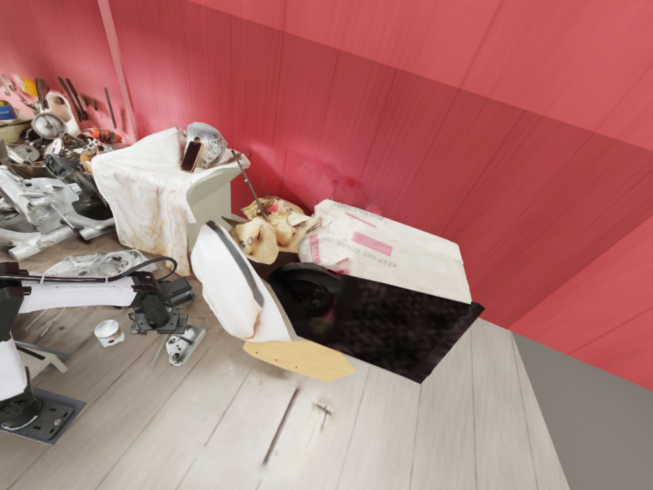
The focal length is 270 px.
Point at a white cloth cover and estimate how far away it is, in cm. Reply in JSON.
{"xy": [144, 208], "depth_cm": 105.1}
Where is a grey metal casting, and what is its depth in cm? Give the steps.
Pixel: (183, 343)
Edge pixels: (171, 335), (193, 351)
Apparent size = sqrt((193 - 171)^2 + (351 - 335)^2) = 27 px
True size ≈ 9.5 cm
Distance = focal length * true size / apparent size = 270 * 9.5 / 27 = 95.0 cm
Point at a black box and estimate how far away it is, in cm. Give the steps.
Pixel: (400, 326)
Edge pixels: (280, 302), (453, 344)
Apparent size = sqrt((453 - 280)^2 + (344 - 302)^2) = 178 px
True size ≈ 64.8 cm
Distance = focal length * true size / apparent size = 270 * 64.8 / 178 = 98.3 cm
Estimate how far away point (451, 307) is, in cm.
107.4
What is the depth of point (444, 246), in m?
1.135
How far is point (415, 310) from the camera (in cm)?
103.9
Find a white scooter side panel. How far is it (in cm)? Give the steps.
Pixel: (215, 246)
Edge pixels: (198, 235), (266, 341)
Apparent size = sqrt((266 - 198)^2 + (341 - 235)^2) = 126 px
True size ≈ 45.3 cm
Distance = focal length * true size / apparent size = 270 * 45.3 / 126 = 97.1 cm
